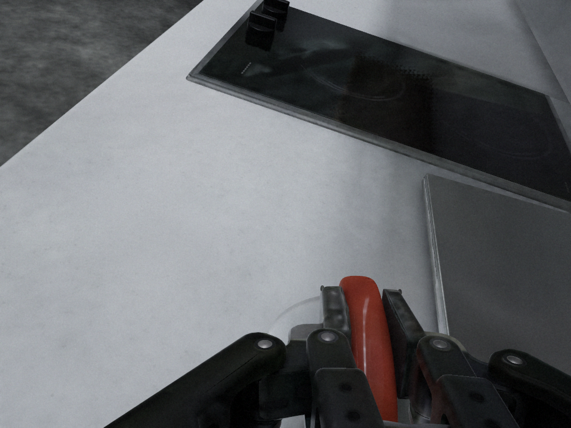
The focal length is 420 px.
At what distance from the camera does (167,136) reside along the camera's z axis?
40.1 cm

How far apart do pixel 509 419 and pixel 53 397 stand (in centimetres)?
23.3

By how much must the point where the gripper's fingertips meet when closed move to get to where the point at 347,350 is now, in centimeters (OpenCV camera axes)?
(-1.3, -0.2, -5.3)

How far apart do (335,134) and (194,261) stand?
9.35 inches

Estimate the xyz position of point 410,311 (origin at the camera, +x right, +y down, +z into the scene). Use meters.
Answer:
(0.044, 0.034, 0.146)

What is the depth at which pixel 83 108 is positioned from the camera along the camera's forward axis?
400 millimetres

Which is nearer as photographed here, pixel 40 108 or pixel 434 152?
pixel 434 152

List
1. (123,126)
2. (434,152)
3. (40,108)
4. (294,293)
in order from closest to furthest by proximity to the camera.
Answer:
(294,293)
(123,126)
(434,152)
(40,108)

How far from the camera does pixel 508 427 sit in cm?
8.3

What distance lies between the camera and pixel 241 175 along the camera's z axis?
1.271ft

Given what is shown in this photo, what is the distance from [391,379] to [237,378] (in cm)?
5.7

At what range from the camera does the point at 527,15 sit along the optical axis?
0.999 metres

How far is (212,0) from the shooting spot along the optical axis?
64.2cm

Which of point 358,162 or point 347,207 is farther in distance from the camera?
point 358,162

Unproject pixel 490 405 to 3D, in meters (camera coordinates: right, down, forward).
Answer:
(0.044, 0.041, 0.089)

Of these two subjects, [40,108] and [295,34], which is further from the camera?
[40,108]

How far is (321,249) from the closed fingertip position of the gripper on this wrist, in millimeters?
181

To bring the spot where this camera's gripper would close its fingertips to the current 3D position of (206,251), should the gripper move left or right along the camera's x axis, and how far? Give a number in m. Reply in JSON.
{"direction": "left", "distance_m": 0.091}

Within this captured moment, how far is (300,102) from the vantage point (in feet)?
1.593

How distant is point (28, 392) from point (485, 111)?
59.9cm

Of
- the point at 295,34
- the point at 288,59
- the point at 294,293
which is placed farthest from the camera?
the point at 295,34

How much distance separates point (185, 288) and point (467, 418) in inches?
9.27

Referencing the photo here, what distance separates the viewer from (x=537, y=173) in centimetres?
50.0

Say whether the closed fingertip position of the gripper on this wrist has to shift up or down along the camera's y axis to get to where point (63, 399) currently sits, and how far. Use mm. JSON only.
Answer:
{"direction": "down", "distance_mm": 63}

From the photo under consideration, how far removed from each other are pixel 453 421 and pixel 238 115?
15.85 inches

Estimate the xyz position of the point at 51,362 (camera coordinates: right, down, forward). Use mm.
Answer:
(-135, 86, 242)

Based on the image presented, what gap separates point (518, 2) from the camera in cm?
107.9
